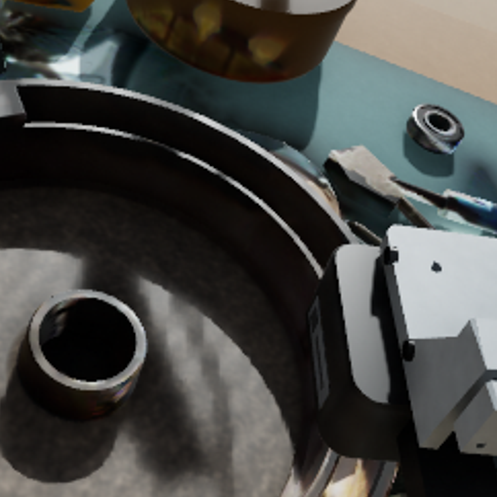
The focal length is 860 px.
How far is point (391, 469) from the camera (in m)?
0.233
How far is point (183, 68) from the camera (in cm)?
41.3
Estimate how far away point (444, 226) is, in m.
0.391
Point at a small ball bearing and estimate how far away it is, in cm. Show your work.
Position in the image: (440, 122)
Opposite edges: (411, 113), (457, 144)
Span in the image = √((457 − 411)² + (144 − 113)²) = 55 px
Real span ≈ 2.7 cm
Depth = focal length × real span / span in the image = 860 × 2.7 / 55 = 42.2 cm
